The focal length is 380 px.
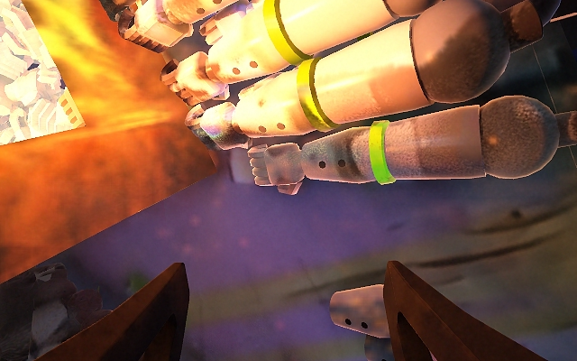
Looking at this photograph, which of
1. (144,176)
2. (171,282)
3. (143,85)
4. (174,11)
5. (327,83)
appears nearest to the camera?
(171,282)

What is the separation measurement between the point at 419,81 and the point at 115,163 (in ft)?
0.51

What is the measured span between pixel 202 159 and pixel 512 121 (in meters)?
0.18

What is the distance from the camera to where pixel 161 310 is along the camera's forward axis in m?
0.09

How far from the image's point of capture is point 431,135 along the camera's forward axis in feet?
0.57

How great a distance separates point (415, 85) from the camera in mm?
138

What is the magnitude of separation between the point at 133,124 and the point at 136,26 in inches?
2.10

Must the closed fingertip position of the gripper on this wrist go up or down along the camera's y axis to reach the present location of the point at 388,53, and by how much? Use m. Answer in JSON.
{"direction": "up", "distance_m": 0.076}

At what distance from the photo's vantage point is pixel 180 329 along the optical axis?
10.8 centimetres

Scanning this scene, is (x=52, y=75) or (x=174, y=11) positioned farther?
(x=52, y=75)

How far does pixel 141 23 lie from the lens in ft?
0.65

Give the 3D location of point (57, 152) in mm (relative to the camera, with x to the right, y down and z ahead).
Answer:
(-108, -13, 177)

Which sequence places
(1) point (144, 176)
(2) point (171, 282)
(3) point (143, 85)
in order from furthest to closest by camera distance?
(3) point (143, 85) → (1) point (144, 176) → (2) point (171, 282)

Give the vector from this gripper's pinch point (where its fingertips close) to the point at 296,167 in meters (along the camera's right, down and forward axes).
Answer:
(0.005, -0.037, 0.103)

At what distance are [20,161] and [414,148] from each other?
0.17 meters

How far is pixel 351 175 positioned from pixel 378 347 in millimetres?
114

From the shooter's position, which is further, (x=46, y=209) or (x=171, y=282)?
(x=46, y=209)

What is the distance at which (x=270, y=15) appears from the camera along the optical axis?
6.42 inches

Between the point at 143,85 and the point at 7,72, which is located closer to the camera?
the point at 143,85

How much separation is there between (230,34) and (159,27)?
1.76 inches

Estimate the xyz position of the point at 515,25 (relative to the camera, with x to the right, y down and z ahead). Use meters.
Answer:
(0.075, -0.051, 0.125)

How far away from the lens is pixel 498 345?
0.224 ft

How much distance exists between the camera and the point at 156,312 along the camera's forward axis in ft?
0.29

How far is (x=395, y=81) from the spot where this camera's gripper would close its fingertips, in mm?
81

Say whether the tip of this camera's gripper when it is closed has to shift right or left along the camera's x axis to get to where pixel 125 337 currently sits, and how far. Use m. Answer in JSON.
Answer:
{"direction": "left", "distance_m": 0.031}

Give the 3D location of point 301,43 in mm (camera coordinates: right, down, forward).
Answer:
(6, -60, 165)

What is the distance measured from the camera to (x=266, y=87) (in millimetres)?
178
